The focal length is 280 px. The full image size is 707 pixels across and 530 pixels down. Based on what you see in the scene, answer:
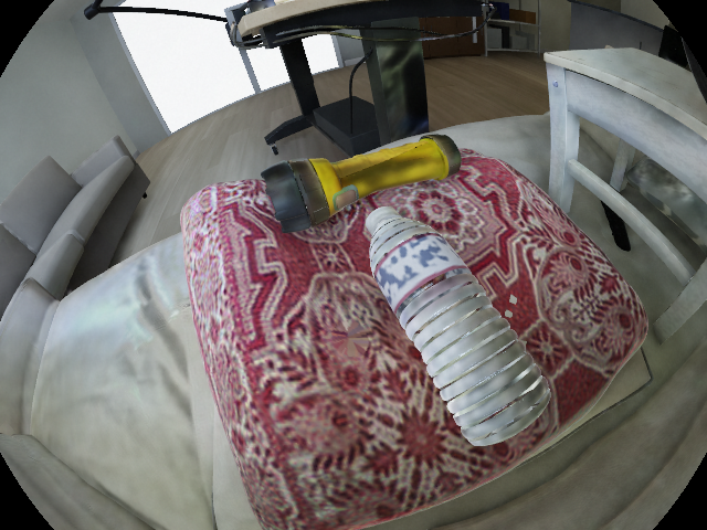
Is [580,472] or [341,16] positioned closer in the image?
[580,472]

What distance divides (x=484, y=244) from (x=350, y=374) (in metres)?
0.17

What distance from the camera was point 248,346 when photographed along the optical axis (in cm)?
17.3

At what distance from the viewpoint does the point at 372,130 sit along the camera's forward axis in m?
0.94

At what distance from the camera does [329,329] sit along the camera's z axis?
19.0cm

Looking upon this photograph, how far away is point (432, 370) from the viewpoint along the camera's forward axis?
15.7cm

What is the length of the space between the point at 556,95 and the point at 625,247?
278 mm

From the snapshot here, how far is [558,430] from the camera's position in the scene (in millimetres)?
145

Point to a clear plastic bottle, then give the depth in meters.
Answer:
(433, 314), 0.160 meters

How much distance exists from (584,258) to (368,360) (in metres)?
0.22

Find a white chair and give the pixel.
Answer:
(577,88)

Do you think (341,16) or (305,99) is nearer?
(341,16)

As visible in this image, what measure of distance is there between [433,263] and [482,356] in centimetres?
6.8

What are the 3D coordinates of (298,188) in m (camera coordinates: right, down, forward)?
(-0.044, -0.062, 0.214)

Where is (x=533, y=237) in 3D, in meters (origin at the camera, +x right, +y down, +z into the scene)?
(0.169, -0.026, 0.221)

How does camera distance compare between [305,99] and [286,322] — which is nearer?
[286,322]

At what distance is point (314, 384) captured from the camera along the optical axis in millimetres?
165

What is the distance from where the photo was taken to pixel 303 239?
0.24 metres

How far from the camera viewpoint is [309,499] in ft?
0.42
